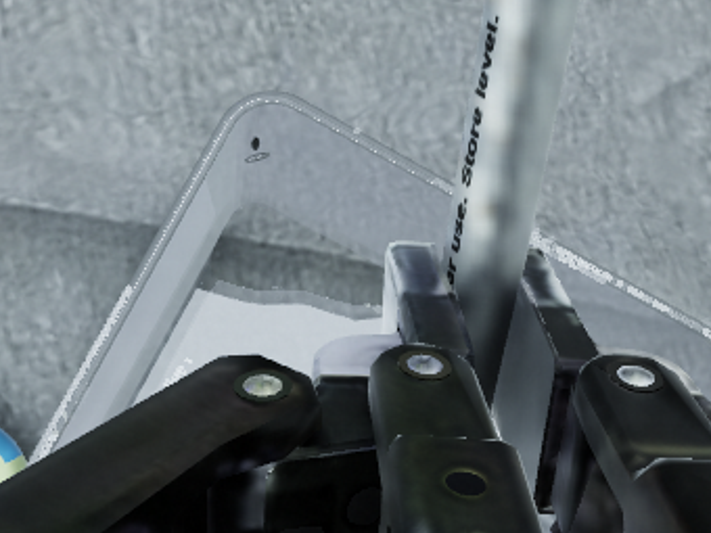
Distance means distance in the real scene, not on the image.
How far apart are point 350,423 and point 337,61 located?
0.532 feet

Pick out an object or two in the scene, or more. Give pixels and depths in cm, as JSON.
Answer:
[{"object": "pen", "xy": [488, 212], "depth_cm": 14.8}]

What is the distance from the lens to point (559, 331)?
0.473 feet

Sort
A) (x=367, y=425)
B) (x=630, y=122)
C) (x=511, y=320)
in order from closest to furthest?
(x=367, y=425)
(x=511, y=320)
(x=630, y=122)

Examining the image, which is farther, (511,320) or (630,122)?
(630,122)

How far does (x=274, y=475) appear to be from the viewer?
0.117 m

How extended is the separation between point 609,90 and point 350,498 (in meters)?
0.186

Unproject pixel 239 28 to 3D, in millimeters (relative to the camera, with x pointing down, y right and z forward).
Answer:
(-57, -28, 269)

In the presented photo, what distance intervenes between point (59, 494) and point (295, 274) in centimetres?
16.2

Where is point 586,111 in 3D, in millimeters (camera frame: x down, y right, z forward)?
(-38, 57, 283)

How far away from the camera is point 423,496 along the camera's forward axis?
0.095 m

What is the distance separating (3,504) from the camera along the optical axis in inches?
3.78

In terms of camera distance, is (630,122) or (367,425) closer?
(367,425)

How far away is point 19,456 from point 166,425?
0.482ft

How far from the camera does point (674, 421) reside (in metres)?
0.120

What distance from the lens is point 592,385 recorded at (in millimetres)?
126

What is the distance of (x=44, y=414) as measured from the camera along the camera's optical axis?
256 millimetres

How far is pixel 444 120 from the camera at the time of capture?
0.275 metres
